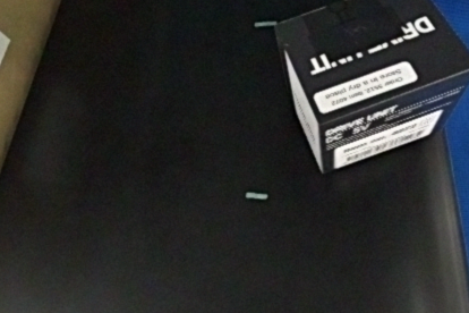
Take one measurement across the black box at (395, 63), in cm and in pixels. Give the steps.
True size ≈ 6.7 cm
Opposite edges: (292, 102), (460, 39)
Apparent size = √((460 - 292)² + (102 - 39)²) = 179 px
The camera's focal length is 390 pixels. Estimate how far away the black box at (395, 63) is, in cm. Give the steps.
Distance = focal length × true size / apparent size = 390 × 6.7 / 179 = 14.6 cm
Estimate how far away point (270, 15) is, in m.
0.224
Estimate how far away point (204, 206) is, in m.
0.181
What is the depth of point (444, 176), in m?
0.175
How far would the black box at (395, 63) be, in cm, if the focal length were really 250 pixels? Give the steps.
Distance = focal length × true size / apparent size = 250 × 6.7 / 179 = 9.4 cm
